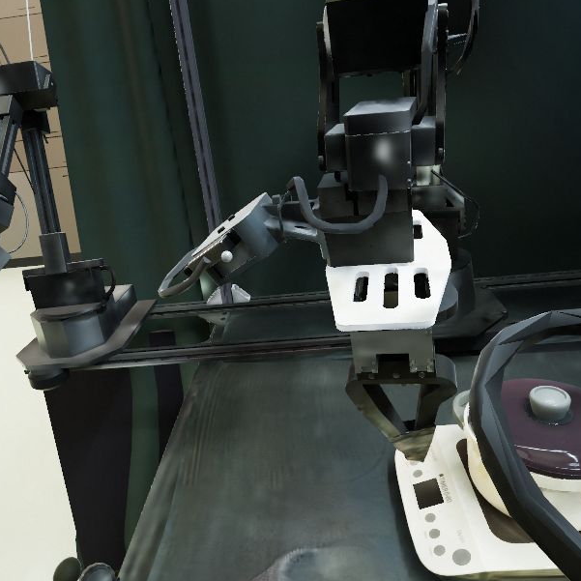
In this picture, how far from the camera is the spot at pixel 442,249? 27.3 cm
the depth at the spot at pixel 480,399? 8.3 cm
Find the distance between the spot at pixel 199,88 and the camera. 73.9 cm
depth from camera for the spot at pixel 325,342 69.5 cm
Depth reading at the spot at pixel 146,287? 93.2 cm
